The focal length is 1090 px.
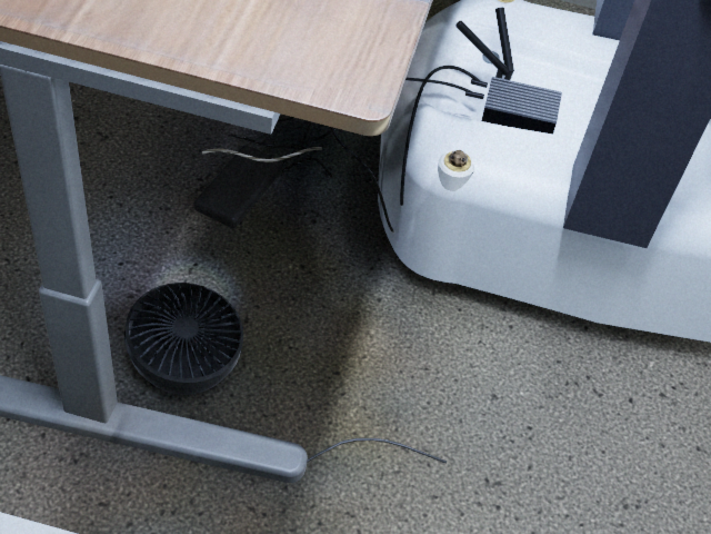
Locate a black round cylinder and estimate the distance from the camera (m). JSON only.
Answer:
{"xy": [194, 333], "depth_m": 1.912}

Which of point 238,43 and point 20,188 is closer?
point 238,43

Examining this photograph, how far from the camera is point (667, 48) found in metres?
1.485

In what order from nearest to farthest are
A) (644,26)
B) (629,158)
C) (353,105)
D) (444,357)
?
1. (353,105)
2. (644,26)
3. (629,158)
4. (444,357)

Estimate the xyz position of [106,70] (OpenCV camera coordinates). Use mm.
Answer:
(-280, -220, 1222)

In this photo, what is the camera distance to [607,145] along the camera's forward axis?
1640mm

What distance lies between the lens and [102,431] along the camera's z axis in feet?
6.019

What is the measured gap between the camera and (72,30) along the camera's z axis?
122.0 cm

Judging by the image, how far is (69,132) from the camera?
134.0 centimetres

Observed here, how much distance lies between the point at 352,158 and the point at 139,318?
64.9cm

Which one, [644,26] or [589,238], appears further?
[589,238]

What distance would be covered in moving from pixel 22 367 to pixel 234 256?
0.453 meters

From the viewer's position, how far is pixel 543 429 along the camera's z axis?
1.962m

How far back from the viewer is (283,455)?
1838 millimetres

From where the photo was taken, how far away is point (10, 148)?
2249mm

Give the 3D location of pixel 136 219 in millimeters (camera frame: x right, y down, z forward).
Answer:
(-436, -94, 2166)

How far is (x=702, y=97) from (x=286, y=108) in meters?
0.660

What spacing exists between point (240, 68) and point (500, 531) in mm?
981
